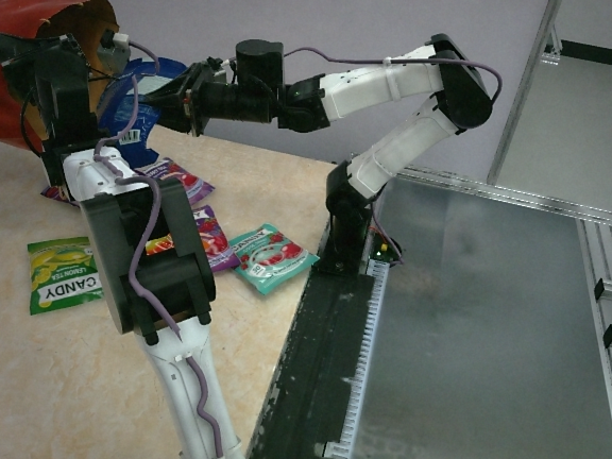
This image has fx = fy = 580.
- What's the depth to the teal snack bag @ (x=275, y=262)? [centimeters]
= 101.0
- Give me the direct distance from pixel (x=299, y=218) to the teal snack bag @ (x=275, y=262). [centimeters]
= 16.5
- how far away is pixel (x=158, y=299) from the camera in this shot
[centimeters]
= 53.1
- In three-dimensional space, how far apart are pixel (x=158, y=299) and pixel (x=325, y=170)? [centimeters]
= 79.2
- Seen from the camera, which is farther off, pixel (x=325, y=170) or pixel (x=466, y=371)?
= pixel (x=325, y=170)
